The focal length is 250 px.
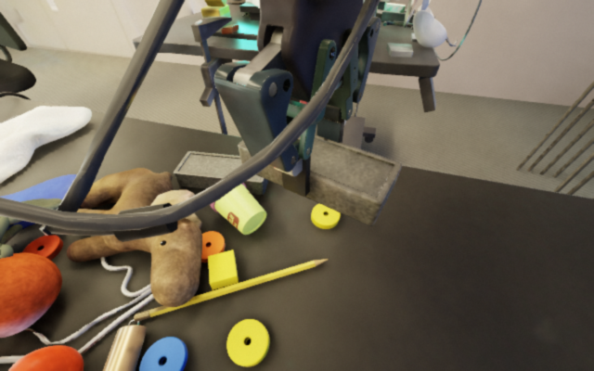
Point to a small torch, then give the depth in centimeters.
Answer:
[127,351], 20.8 centimeters

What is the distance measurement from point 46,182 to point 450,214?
1.785 ft

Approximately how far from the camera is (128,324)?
0.769 ft

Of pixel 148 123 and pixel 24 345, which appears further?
pixel 148 123

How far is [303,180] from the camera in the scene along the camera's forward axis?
0.600 feet

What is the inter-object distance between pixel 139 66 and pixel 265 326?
233 mm

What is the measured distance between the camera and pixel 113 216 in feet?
0.236

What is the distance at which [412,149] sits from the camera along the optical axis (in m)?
1.598

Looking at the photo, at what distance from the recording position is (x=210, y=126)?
5.882 ft

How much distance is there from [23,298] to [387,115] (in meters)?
1.999

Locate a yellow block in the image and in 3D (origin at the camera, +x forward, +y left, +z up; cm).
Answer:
(222, 261), at (26.7, 7.9, -8.0)

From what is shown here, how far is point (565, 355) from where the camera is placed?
0.220 meters

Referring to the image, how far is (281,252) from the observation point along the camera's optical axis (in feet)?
0.953

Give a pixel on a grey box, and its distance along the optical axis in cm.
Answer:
(334, 186), 17.7 cm

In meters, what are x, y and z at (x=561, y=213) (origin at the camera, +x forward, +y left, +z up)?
(0.328, -0.341, -0.037)

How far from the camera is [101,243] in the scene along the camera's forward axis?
0.273 meters

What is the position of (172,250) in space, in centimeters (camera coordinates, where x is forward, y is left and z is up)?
(23.7, 11.7, -6.1)

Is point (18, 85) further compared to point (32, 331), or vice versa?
point (18, 85)

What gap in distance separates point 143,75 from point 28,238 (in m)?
0.370

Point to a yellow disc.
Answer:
(237,342)

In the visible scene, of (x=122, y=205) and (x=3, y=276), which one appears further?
(x=122, y=205)
